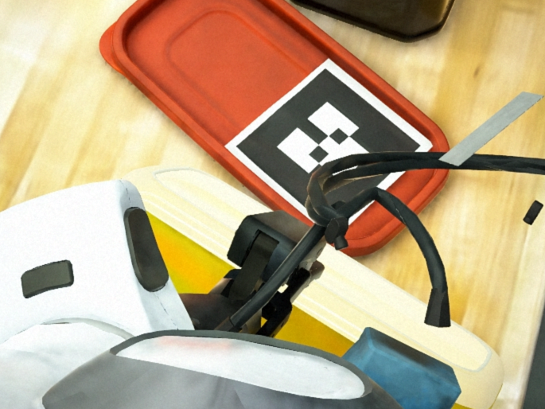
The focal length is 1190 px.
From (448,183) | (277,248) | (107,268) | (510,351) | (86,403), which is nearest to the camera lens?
(86,403)

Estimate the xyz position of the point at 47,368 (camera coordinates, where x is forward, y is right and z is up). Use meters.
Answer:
(0.352, -0.067, -0.049)

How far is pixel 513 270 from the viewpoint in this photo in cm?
73.8

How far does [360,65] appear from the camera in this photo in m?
0.785

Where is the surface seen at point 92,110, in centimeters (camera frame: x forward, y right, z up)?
(78.1, -11.8, 6.2)

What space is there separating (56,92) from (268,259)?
0.328m

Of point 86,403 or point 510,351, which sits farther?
point 510,351

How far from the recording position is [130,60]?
783 mm

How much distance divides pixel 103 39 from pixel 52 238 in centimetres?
39.4

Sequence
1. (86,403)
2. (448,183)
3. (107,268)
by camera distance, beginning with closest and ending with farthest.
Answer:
1. (86,403)
2. (107,268)
3. (448,183)

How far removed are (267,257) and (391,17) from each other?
330mm

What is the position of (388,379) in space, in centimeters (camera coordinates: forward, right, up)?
(41.8, 4.1, -6.2)

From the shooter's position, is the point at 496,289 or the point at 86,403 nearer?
the point at 86,403

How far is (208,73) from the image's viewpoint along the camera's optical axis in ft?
2.600

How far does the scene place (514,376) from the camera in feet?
2.327

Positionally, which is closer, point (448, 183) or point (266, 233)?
point (266, 233)

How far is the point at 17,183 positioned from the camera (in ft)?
2.486

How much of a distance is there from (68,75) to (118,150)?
2.63 inches

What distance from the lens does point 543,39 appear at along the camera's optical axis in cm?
81.2

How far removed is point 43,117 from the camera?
2.554 ft

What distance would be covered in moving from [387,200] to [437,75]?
1.203 ft

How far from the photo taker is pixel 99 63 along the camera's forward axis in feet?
2.614

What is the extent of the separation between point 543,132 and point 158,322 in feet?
1.431
